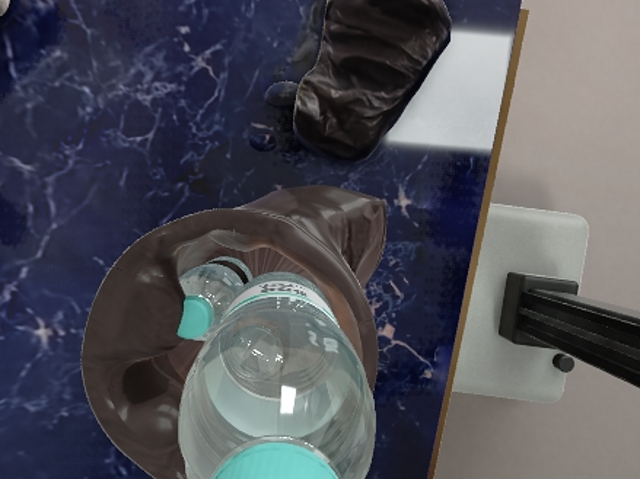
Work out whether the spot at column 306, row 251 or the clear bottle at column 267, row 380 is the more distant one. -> The spot at column 306, row 251
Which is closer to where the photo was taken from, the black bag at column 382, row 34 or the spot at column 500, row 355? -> The black bag at column 382, row 34
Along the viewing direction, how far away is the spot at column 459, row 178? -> 0.584 metres
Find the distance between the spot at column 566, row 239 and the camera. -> 1.191 metres
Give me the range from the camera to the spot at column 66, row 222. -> 0.556 metres
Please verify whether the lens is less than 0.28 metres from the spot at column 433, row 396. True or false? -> False
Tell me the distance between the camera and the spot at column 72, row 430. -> 0.565 metres
